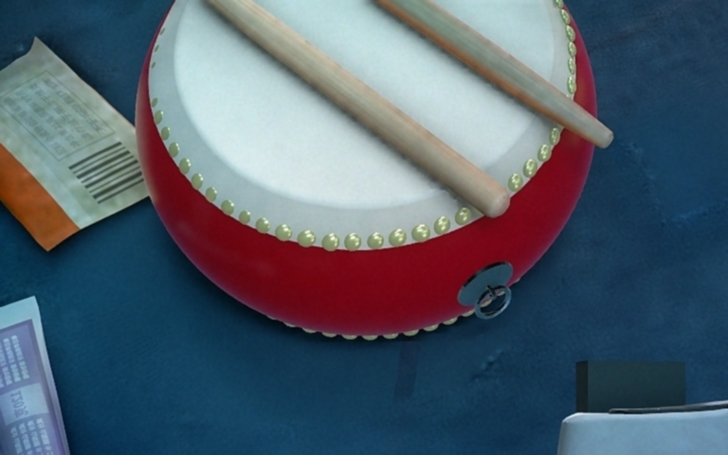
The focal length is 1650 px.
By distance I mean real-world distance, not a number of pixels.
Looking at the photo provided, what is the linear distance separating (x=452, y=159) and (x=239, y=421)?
0.190m

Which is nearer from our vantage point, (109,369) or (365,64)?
(365,64)

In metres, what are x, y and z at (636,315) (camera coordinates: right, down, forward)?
(0.143, 0.046, 0.867)

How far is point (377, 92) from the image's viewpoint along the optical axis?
794 millimetres

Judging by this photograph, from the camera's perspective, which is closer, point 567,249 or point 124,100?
point 567,249

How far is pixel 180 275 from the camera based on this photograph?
2.923 feet

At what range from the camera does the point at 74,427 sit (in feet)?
2.783

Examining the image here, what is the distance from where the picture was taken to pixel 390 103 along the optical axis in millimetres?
774

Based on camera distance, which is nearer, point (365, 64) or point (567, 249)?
point (365, 64)

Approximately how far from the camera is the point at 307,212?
76.7cm

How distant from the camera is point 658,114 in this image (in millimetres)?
930

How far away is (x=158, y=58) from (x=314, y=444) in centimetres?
20.9

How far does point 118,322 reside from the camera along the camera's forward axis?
0.878 meters

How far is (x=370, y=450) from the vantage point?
835 mm

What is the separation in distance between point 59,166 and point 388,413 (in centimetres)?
23.3

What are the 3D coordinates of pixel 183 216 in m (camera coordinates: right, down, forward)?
(-0.088, -0.005, 0.807)

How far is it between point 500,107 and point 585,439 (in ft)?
1.320

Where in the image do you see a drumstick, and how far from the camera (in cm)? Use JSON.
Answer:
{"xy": [409, 136], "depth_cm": 76.2}
